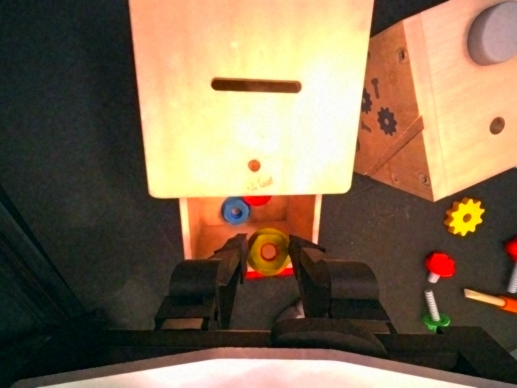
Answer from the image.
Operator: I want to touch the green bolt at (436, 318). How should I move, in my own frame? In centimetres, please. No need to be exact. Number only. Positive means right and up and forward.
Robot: (26, -19, 15)
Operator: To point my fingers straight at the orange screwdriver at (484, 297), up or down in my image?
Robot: down
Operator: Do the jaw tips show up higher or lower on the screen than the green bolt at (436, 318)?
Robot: higher
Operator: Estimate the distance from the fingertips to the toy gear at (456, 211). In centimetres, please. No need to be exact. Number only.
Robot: 30
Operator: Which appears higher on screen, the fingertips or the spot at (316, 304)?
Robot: the fingertips
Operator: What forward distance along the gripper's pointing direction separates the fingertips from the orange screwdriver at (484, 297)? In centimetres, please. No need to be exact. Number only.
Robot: 16
